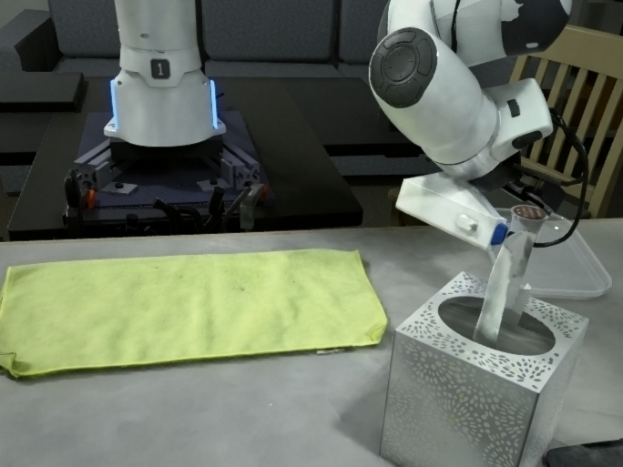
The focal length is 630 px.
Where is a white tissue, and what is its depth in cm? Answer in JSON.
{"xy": [503, 284], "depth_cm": 43.6}
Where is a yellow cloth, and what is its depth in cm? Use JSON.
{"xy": [288, 300], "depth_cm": 70.6}
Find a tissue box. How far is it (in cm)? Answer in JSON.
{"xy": [443, 390], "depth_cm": 45.7}
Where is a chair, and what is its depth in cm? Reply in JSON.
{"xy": [579, 47], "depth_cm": 172.6}
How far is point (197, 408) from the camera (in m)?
0.561
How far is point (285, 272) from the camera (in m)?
0.752
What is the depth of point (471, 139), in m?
0.635
